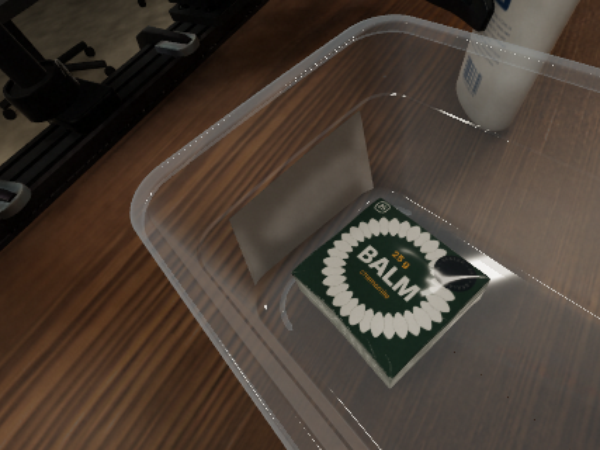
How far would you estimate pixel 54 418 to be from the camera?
0.18 meters

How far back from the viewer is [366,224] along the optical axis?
0.17 m

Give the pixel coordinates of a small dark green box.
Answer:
(409, 304)

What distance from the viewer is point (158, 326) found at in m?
0.20

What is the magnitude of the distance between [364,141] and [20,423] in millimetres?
237

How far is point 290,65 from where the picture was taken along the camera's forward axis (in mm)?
310

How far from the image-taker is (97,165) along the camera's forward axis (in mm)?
288

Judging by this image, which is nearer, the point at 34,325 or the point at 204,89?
the point at 34,325

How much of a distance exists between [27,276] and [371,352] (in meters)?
0.24

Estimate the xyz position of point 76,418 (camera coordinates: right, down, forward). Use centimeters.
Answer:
(-11.6, 10.1, 17.6)

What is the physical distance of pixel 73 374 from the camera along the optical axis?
19.0 centimetres

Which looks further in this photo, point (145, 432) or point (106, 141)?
point (106, 141)

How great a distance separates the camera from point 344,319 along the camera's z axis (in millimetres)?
147

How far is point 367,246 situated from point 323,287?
0.094ft

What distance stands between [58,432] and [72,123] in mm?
223

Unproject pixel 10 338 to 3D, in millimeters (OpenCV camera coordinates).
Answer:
(-180, 71, 211)

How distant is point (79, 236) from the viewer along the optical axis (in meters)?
0.25

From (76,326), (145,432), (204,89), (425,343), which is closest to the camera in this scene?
(425,343)
